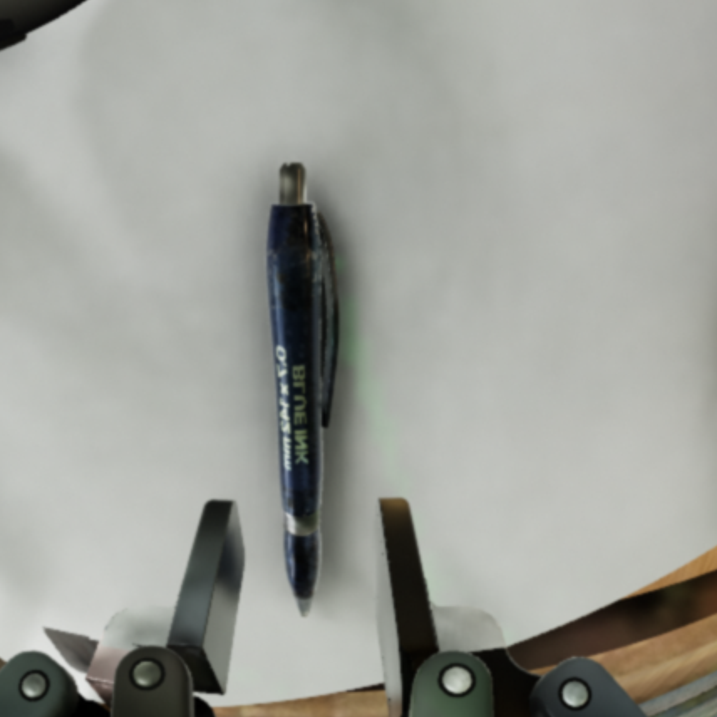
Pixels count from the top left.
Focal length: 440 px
What's the z-distance of the blue pen at (302,471) from the camera? 10.3 cm
How far is the point at (247,263) to the blue pen at (302,471)? 5.0 cm
how much farther is the point at (640,538) compared to the point at (173,47) 8.0 cm
distance from the point at (667,275) to the point at (41,312)? 16.1 cm
